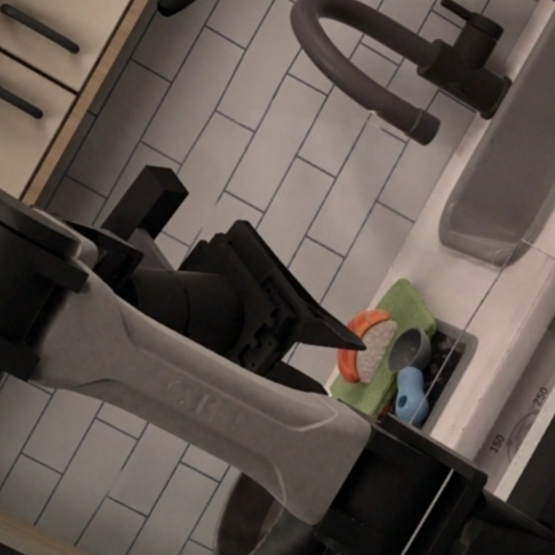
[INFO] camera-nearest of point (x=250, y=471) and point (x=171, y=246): Point (x=250, y=471).
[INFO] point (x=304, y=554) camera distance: 1.81 metres.
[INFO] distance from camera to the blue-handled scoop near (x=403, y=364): 1.83 metres.
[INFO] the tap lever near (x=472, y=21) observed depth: 1.95 metres.
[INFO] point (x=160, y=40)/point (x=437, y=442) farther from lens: Point (x=160, y=40).
